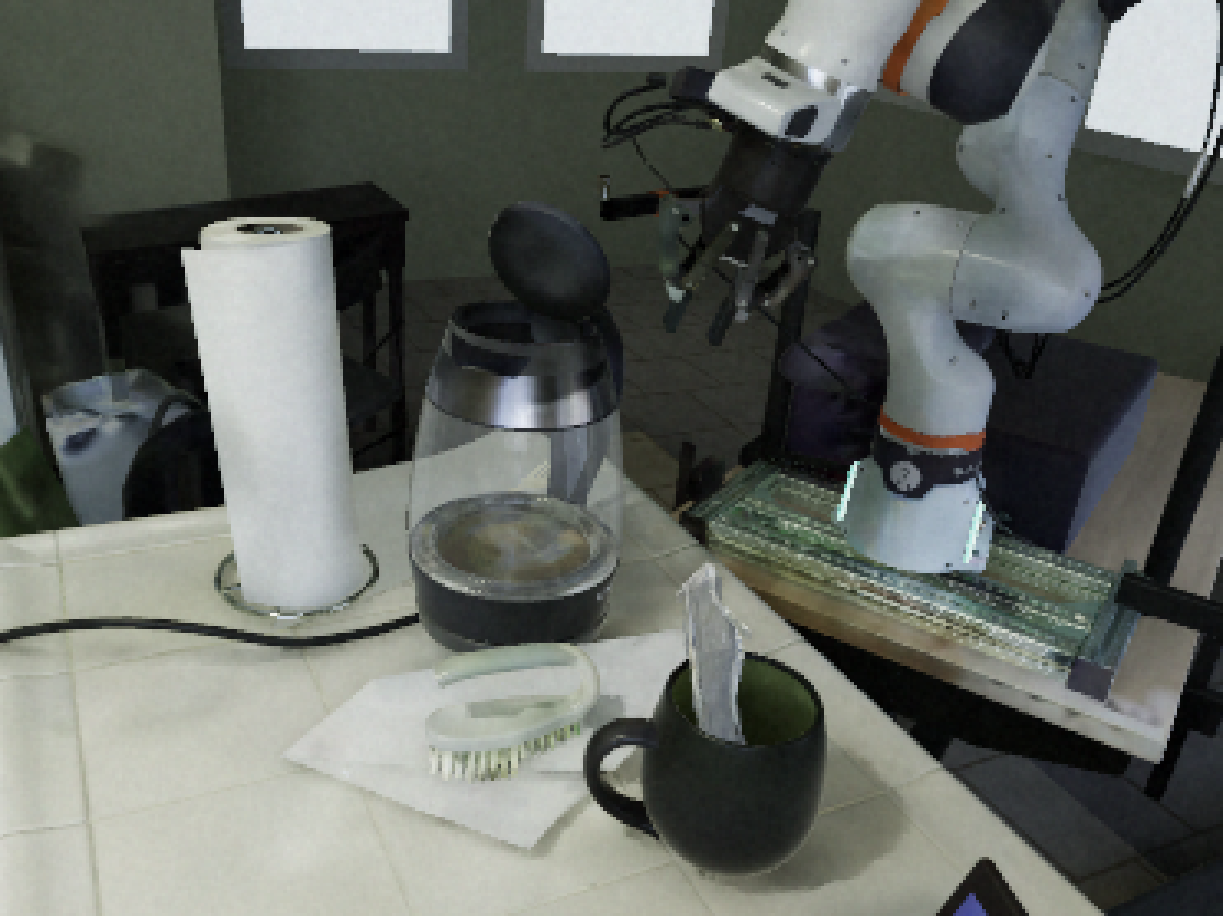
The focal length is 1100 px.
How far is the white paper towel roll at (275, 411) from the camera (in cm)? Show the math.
Real span ~ 9.5 cm
Edge pixels: (211, 418), (345, 405)
Apparent span = sqrt((345 - 211)**2 + (418 - 405)**2) = 135 px
Depth = focal length * real span / apparent span = 1100 * 9.5 / 135 = 77.4 cm
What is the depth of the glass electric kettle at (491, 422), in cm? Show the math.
Real span ~ 13.8 cm
Edge pixels: (418, 421), (618, 425)
Apparent span = sqrt((618 - 418)**2 + (425 - 421)**2) = 200 px
Depth = focal length * real span / apparent span = 1100 * 13.8 / 200 = 75.9 cm
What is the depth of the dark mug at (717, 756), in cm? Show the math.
Real span ~ 12.2 cm
Edge pixels: (665, 843), (777, 659)
Apparent span = sqrt((777 - 665)**2 + (843 - 659)**2) = 215 px
Depth = focal length * real span / apparent span = 1100 * 12.2 / 215 = 62.4 cm
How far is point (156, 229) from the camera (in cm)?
251.6
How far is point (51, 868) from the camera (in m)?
0.607
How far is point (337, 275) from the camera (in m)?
2.423
